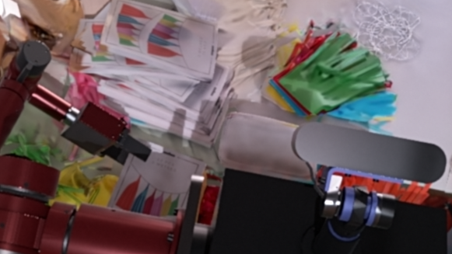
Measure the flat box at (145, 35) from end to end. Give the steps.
Real size ≈ 25.3 cm
Edge pixels: (104, 24), (216, 54)
Apparent size = sqrt((216 - 104)^2 + (54 - 24)^2) = 116 px
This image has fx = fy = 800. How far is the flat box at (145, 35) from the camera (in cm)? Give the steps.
Depth = focal length * real size / apparent size = 800 * 25.3 / 116 = 174.5 cm
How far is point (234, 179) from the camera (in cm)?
100.2
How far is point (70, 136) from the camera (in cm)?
160.7
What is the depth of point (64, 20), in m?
1.78
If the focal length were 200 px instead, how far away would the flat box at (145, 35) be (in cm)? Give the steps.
Depth = focal length * real size / apparent size = 200 * 25.3 / 116 = 43.6 cm
